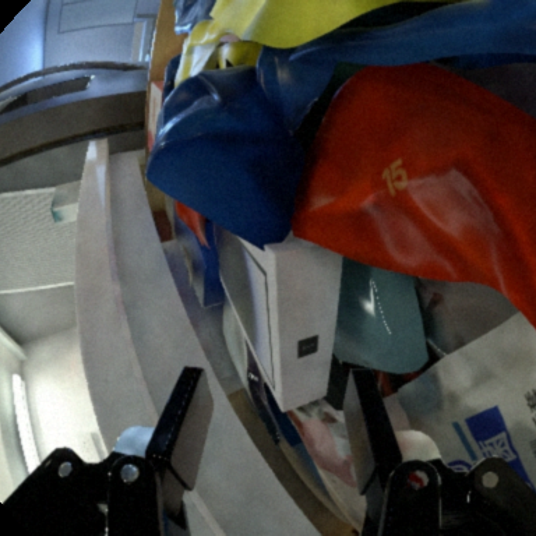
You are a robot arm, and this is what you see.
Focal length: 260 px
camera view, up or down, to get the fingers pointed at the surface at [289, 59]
Go up.
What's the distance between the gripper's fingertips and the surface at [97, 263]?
Approximately 8.2 inches.
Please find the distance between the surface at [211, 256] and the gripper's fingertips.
roughly 7.3 inches
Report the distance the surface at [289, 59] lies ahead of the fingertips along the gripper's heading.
0.5 inches from the fingertips.
